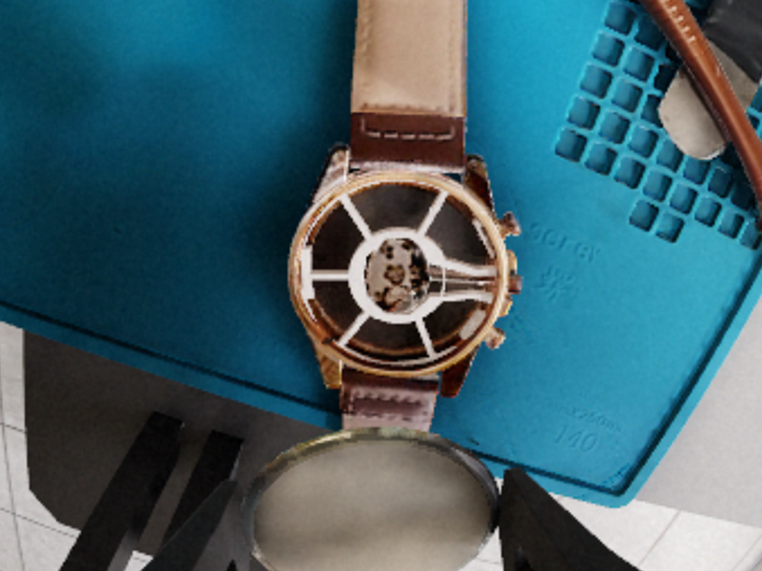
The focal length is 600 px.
Depth-wise, along the approach, the rose gold watch at <392, 144> lies in front of the fingers by 44 mm.
For the fingertips to be even with the white plastic spacer ring at <369, 239>, the arm must advance 44 mm.
The lateral move that lines the hand up with the rose gold watch at <392, 144> is 5 mm right.
